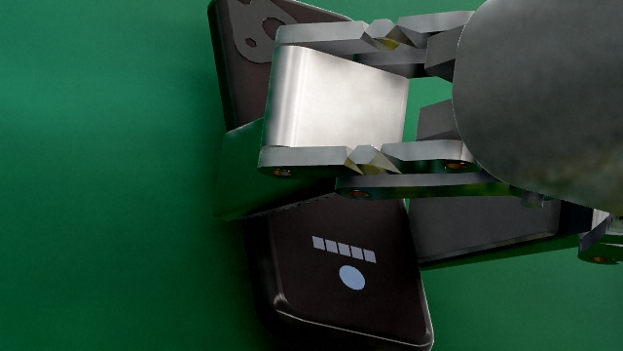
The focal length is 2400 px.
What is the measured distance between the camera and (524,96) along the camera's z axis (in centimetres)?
44.8

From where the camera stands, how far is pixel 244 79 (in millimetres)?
606

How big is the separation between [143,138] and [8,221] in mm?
59

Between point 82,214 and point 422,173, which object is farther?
point 82,214

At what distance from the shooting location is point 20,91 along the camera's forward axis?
1.959 ft

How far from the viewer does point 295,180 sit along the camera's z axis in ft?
1.77

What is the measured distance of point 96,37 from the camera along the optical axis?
628mm

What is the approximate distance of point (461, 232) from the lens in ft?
1.91

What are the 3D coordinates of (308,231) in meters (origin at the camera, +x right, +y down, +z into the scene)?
(-0.001, 0.014, 0.581)

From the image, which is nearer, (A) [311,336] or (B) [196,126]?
(A) [311,336]

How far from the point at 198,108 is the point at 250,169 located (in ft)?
0.23

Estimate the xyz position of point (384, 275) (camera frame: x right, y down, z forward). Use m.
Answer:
(0.018, 0.024, 0.585)

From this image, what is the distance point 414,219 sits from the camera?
23.78 inches

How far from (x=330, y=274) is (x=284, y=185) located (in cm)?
3.9

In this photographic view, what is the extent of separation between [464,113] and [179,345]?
12.9 cm

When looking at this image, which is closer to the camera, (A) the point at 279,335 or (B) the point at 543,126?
(B) the point at 543,126

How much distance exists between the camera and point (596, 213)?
0.54m

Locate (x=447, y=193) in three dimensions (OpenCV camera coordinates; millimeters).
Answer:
(29, 4, 506)

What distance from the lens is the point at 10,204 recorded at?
568mm

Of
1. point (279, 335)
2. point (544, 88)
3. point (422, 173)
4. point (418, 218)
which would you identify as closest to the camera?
point (544, 88)

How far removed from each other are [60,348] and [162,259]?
0.05m

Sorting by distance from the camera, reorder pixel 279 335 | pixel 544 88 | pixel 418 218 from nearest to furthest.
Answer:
pixel 544 88 < pixel 279 335 < pixel 418 218

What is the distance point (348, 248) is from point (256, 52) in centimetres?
6.2
